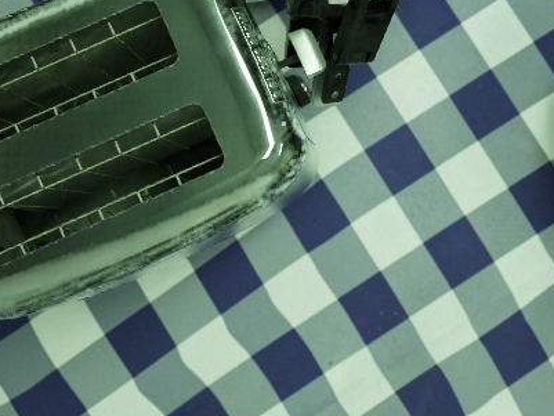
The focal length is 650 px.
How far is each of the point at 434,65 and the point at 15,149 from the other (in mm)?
331

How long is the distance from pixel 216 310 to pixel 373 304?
12.4 centimetres

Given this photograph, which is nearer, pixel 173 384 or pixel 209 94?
pixel 209 94

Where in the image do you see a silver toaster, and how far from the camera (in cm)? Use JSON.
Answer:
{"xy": [180, 101], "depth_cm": 32.8}

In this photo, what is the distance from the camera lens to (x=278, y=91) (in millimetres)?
338

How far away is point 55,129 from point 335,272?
25.8 cm

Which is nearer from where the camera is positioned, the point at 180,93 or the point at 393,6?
the point at 180,93

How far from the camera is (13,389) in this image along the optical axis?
506 mm

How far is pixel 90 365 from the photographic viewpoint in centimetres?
50.7

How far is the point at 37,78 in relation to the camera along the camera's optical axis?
376mm

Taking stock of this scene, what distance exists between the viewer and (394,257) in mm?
511

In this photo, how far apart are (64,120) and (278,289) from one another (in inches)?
9.37

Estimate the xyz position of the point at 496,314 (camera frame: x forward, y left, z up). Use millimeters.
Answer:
(509, -172, -83)

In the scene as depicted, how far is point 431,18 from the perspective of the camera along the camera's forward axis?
1.700ft

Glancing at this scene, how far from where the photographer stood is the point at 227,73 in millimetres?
328

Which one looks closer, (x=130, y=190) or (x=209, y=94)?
(x=209, y=94)

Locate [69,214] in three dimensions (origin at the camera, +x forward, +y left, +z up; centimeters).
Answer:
(45.1, 14.4, -0.5)

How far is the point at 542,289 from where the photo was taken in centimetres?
51.0
